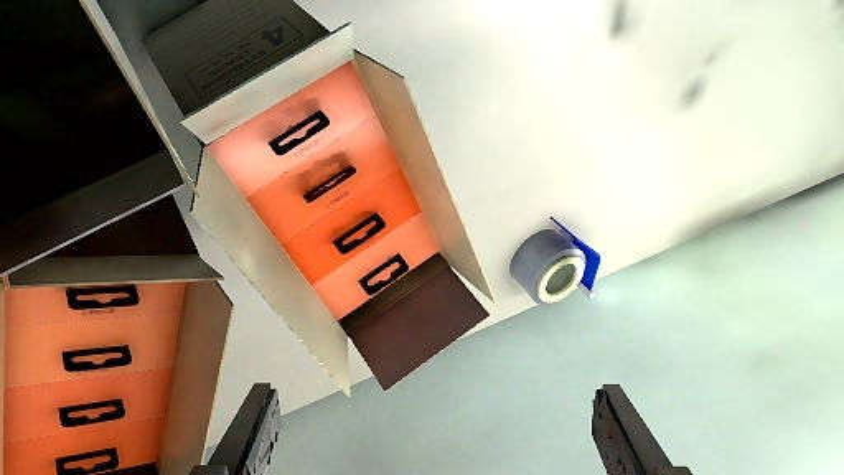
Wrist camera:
What lateral offset do the fingertips have to make up to be aligned with the brown carton seen at 424,315 in centimeters?
left by 0.2 centimeters
Estimate how far the spot at 277,4 sits to the left or right of the gripper tips. I need it in centimeters.
left by 11.3 centimeters
In the wrist cam, what up/down offset separates the end effector's pointing axis from the spot at 103,202 in centimeters?
up by 0.6 centimeters
What's the image-vertical offset of the spot at 277,4 from the gripper's line in the wrist camera in centimeters?
up by 10.8 centimeters
Looking at the image, how far left or right of the fingertips is the spot at 264,236 in centimeters?
left by 11.2 centimeters
